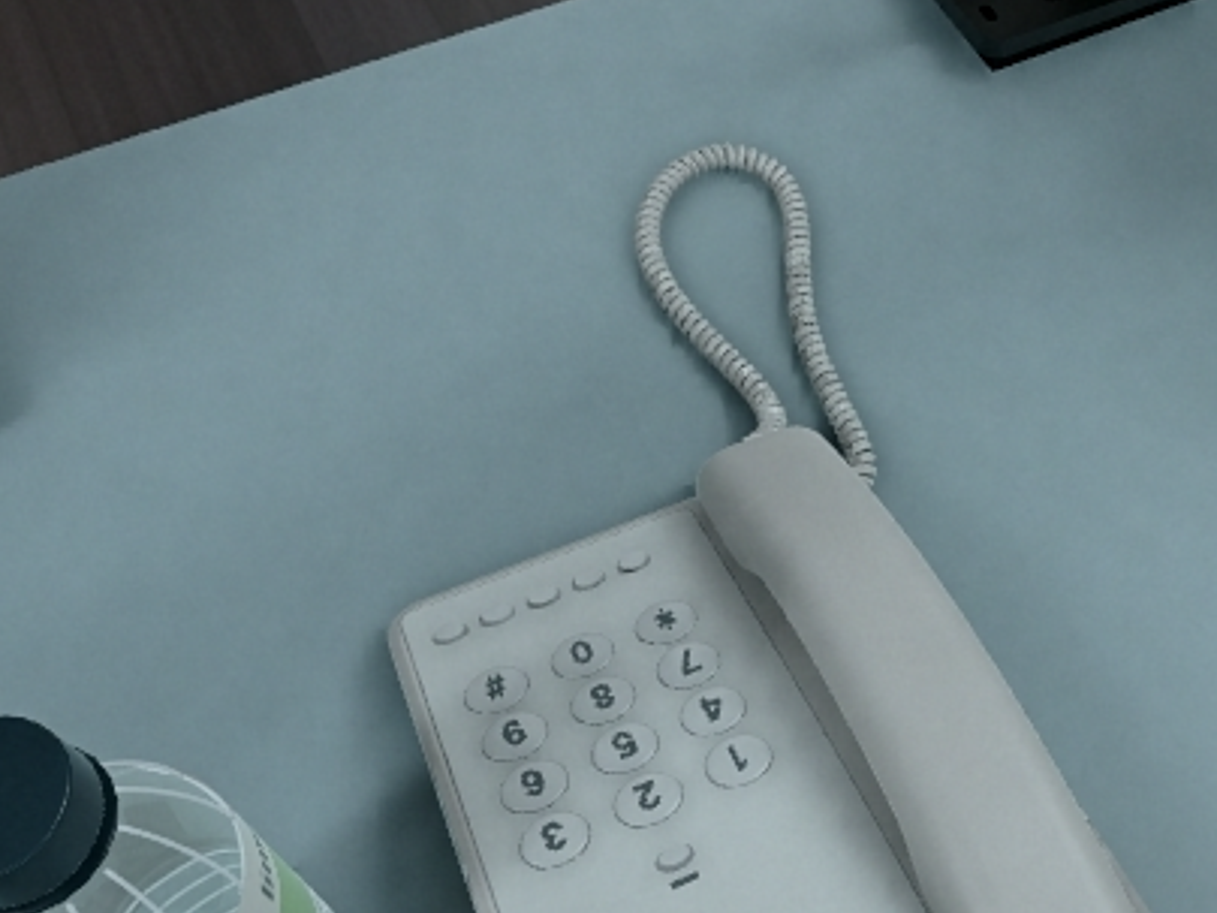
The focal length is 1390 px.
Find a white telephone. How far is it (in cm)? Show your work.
Pixel: (1061, 890)
Endpoints: (868, 758), (1005, 681)
Apparent span = √((1005 − 868)² + (758 − 681)²) = 157 px
Actual span ≈ 4.3 cm
Distance = focal length × actual span / apparent span = 1390 × 4.3 / 157 = 38.1 cm
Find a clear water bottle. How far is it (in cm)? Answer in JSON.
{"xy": [122, 872], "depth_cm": 26.9}
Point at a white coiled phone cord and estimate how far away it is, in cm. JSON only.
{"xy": [652, 248], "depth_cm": 54.9}
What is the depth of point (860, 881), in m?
0.373
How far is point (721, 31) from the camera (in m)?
0.624
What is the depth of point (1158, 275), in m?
0.563
